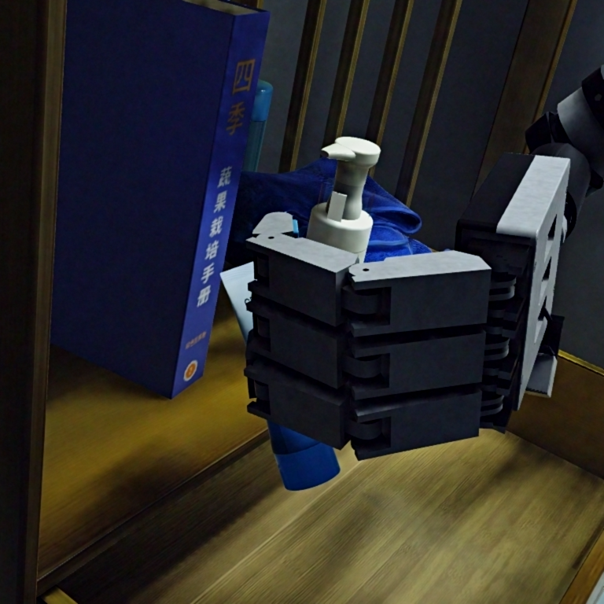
[request] Please tell me the depth of the point at (517, 421) as seen from the camera.
[reply] About 85.8 cm.
[request] Please tell me whether the point at (129, 167) or the point at (374, 351) is farther from the camera.
[reply] The point at (129, 167).
[request] What is the true 3D distance from the point at (517, 421) to the point at (584, 167)?
[reply] About 36.3 cm.
[request] Tell me the distance from the viewpoint to the point at (517, 582).
[reply] About 67.6 cm.
[request] What's farther from the viewpoint: the point at (584, 167) or the point at (596, 410)?
[reply] The point at (596, 410).
